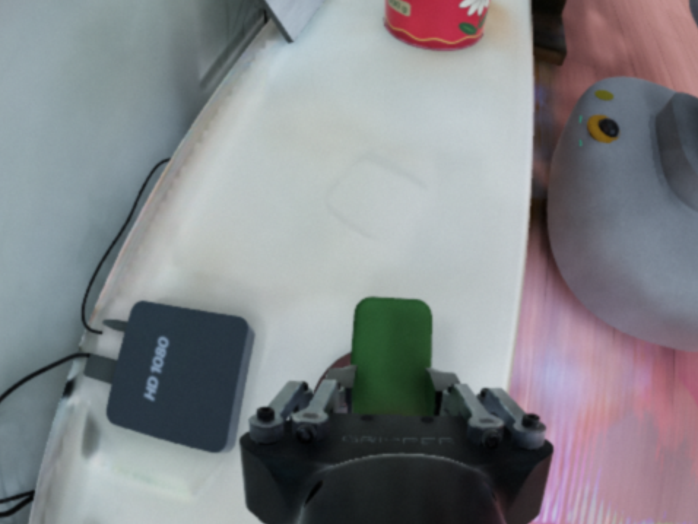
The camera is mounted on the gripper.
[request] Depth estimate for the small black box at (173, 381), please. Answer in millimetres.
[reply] 275 millimetres
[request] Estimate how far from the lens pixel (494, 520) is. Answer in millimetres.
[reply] 66 millimetres
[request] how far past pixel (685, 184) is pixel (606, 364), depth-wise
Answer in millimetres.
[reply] 195 millimetres
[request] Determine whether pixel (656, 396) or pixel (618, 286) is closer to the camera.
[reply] pixel (618, 286)
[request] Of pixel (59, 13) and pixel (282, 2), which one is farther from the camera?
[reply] pixel (282, 2)
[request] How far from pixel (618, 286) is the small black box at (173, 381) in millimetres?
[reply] 622 millimetres
